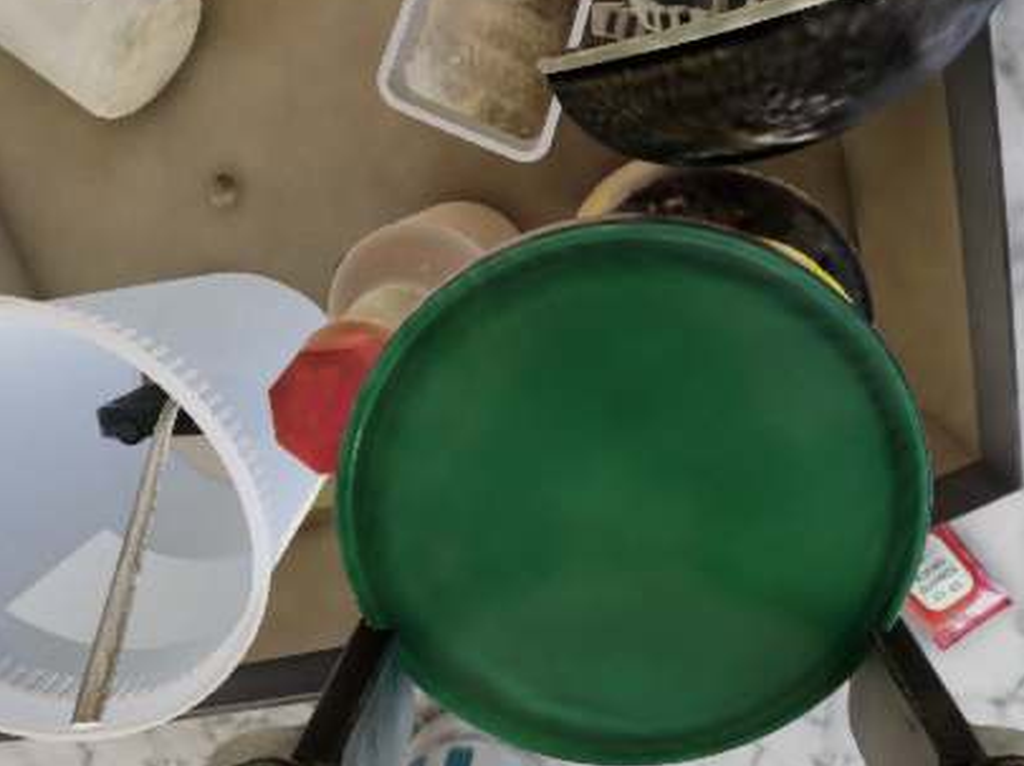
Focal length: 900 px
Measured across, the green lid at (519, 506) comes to 0.09 metres.
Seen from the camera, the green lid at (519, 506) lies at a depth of 0.13 metres.
